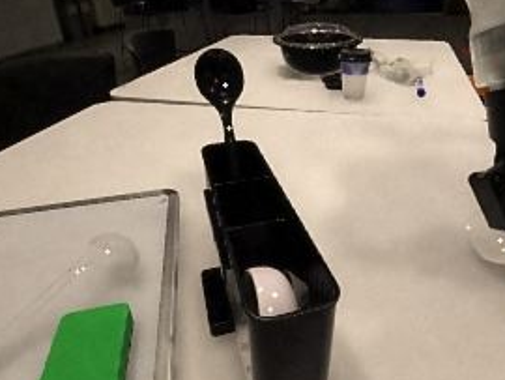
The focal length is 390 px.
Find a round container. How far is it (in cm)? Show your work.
Pixel: (290, 34)
Opposite edges: (273, 35), (360, 35)
Size in the image = 360 − 273 = 87 px
True size ≈ 25.4 cm
Depth = focal length × true size / size in the image = 390 × 25.4 / 87 = 113.9 cm
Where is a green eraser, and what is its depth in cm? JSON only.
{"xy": [101, 337], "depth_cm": 31.0}
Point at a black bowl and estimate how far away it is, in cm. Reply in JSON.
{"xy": [298, 58], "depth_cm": 107.5}
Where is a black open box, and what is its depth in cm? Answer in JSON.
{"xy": [274, 229], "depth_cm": 31.8}
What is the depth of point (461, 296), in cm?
38.6
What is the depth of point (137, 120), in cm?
83.7
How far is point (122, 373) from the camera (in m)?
0.293
